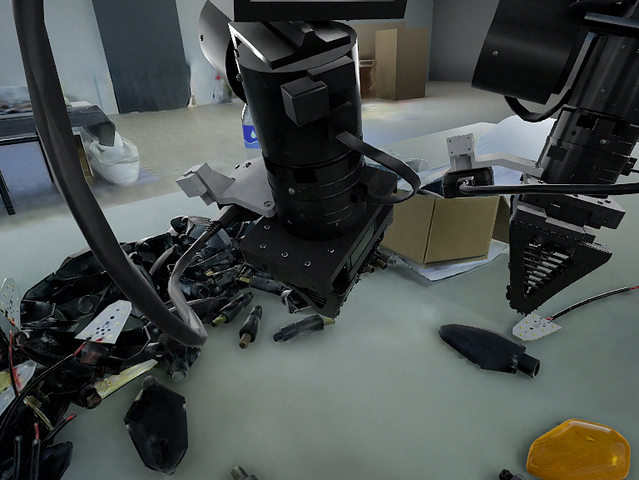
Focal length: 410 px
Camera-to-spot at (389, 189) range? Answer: 0.269 m
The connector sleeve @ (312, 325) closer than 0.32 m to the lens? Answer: No
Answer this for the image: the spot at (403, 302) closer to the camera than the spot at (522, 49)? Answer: No
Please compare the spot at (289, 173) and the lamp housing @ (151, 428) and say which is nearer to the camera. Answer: The spot at (289, 173)
